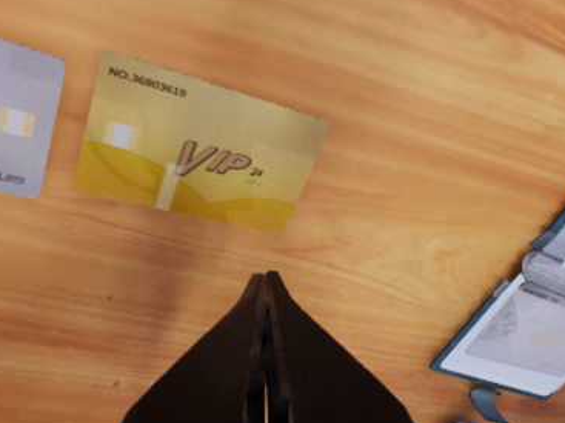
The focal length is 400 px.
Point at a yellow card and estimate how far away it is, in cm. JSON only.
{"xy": [260, 174], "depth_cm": 15.8}
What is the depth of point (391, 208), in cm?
17.8
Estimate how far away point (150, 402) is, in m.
0.072
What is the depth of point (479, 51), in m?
0.154
